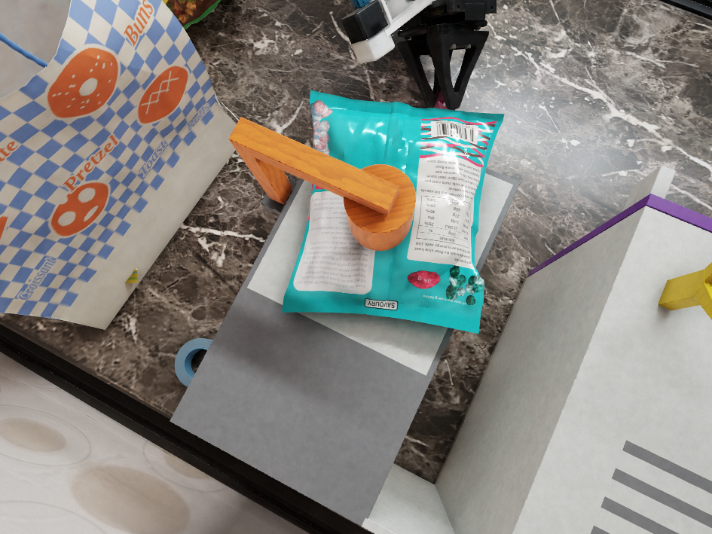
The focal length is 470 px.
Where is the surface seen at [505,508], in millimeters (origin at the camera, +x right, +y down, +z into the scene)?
(87, 141, 274)

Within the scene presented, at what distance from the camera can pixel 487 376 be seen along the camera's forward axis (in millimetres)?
477

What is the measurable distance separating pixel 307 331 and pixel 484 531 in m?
0.165

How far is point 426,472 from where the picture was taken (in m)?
0.492

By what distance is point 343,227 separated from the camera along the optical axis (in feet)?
0.941

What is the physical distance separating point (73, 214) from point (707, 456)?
1.591 ft

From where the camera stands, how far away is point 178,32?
384 mm

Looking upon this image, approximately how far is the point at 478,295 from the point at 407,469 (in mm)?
284

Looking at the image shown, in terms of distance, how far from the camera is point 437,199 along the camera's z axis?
28.1 cm

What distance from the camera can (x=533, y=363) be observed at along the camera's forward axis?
350mm

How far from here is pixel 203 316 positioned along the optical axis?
53.9 centimetres

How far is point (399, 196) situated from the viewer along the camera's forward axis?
24.9 centimetres

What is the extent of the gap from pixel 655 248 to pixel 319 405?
223mm

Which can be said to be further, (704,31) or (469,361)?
(704,31)

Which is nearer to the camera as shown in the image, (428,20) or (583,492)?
(583,492)

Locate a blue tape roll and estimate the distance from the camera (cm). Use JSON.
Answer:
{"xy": [182, 361], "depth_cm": 51.2}

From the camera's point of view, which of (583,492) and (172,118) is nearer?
(583,492)

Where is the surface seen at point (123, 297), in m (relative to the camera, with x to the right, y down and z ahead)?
(-0.263, 0.035, 0.539)
